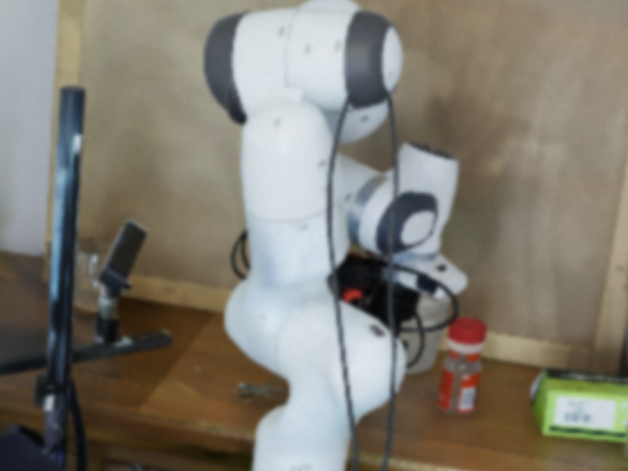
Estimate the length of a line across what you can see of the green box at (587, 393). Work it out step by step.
Real size ≈ 9.9 cm
Edge pixels: (584, 437), (590, 370)
Apparent size = sqrt((590 - 584)^2 + (437 - 370)^2) = 67 px
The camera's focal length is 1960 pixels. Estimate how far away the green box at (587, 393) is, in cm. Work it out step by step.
Depth = focal length * real size / apparent size = 1960 * 9.9 / 67 = 289.6 cm
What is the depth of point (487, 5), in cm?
275.6
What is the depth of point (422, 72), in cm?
282.5
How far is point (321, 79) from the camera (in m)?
2.11
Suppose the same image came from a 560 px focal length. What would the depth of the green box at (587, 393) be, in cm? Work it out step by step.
Depth = focal length * real size / apparent size = 560 * 9.9 / 67 = 82.7 cm
